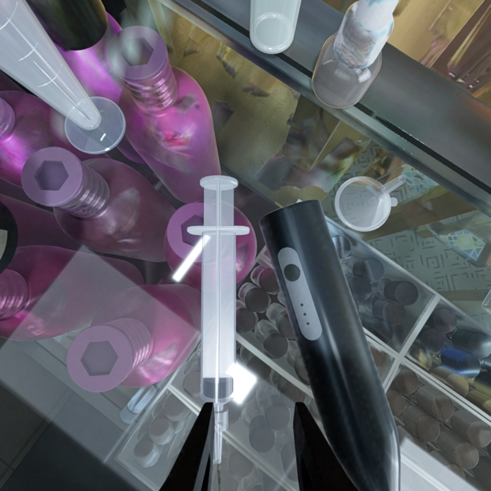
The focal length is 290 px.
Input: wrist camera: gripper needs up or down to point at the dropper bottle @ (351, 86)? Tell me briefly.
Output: Shift up, then it points at the dropper bottle @ (351, 86).
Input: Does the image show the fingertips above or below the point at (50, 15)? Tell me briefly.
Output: The fingertips appear below the point at (50, 15) in the image.
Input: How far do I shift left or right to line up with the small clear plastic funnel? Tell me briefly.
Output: 50mm right.
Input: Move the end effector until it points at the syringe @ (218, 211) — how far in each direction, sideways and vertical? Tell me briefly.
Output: Move 16mm left and 59mm up to align with the syringe.
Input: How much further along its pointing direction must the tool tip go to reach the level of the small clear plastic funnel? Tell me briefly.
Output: Roughly 67mm ahead of the tips.
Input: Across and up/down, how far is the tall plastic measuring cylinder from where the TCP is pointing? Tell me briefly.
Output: Go 74mm left and 122mm up.
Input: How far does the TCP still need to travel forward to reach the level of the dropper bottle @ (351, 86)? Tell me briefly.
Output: 89mm more.
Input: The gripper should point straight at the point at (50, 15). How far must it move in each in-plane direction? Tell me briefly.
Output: Go 97mm left and 143mm up.
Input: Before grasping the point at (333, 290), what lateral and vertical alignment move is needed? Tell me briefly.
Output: Just 33mm right and 35mm up.
